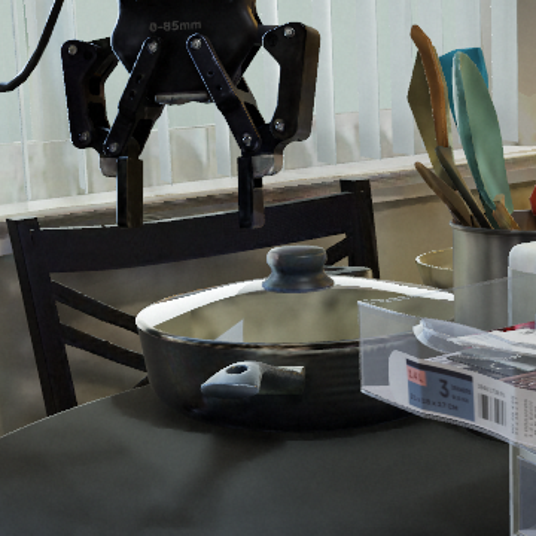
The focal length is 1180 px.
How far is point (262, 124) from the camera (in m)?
0.63
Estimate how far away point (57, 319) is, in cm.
122.7
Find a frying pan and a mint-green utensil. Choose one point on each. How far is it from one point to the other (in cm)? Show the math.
Frying pan: at (268, 387), depth: about 83.6 cm
Mint-green utensil: at (469, 93), depth: about 79.9 cm
Offset in the image plane: about 24.2 cm
Depth offset = 83.6 - 79.9 = 3.7 cm
Straight-line distance = sqrt(offset in the image plane^2 + depth offset^2) = sqrt(24.2^2 + 3.7^2) = 24.5 cm
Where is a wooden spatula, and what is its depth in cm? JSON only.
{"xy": [447, 200], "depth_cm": 82.5}
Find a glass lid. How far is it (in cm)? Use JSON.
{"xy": [206, 317], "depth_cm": 93.3}
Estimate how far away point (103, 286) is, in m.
1.39
